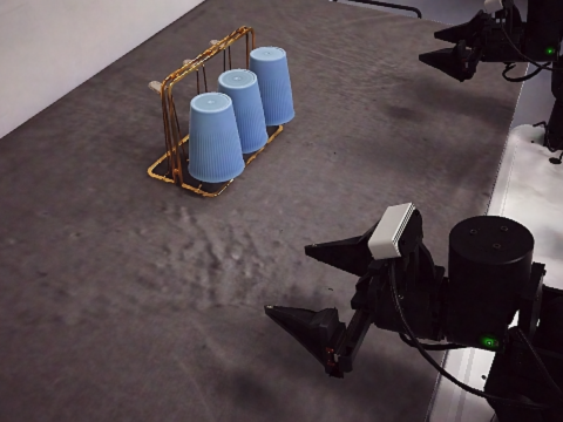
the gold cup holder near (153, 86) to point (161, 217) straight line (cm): 19.1
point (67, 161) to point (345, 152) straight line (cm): 45.7
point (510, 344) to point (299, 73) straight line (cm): 80.5
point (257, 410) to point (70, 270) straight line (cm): 31.6
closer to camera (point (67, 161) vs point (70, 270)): point (70, 270)
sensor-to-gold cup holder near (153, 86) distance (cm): 83.5
